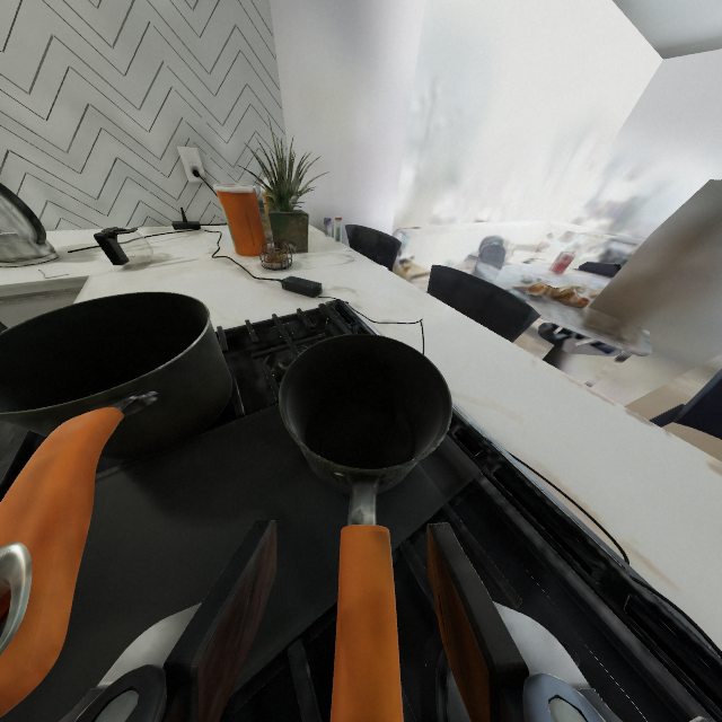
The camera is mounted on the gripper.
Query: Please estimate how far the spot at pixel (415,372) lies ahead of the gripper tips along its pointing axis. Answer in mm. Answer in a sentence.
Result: The remaining forward travel before the fingers are even with the spot at pixel (415,372) is 183 mm.
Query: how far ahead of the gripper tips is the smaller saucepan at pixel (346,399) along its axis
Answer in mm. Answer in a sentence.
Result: The smaller saucepan lies ahead of the gripper tips, along the gripper axis, by 248 mm.
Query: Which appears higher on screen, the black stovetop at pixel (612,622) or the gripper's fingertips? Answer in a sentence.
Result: The gripper's fingertips are higher in the photo.
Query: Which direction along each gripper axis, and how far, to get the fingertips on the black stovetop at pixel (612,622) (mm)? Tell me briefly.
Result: You'd move 223 mm right, 161 mm down and 103 mm forward.
